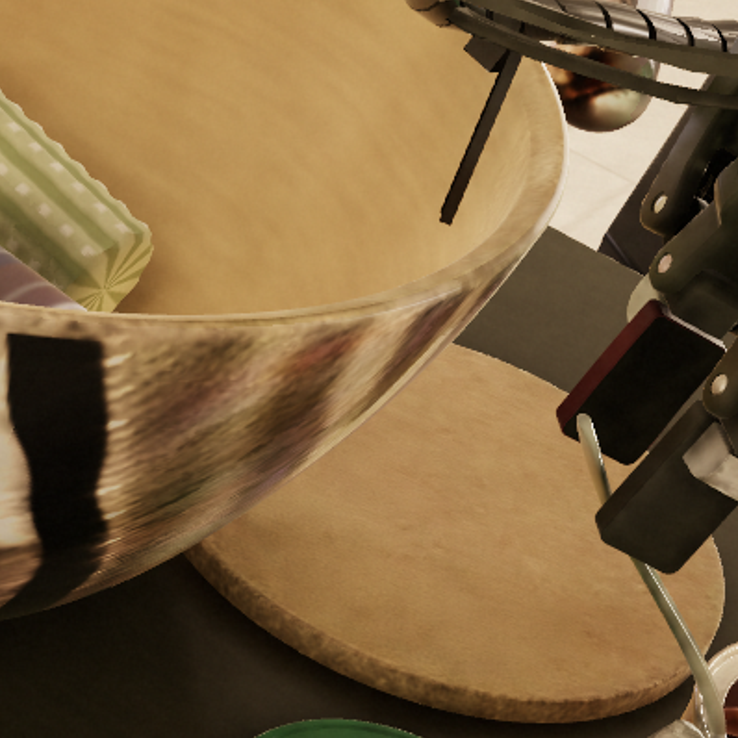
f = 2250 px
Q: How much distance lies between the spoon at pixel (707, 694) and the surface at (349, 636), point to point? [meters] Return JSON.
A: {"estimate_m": 0.119}
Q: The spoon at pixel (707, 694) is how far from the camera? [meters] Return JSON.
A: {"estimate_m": 0.535}
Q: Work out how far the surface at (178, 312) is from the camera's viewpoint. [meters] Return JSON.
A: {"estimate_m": 0.665}
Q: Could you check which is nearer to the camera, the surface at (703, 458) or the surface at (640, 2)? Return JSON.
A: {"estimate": "surface at (703, 458)"}
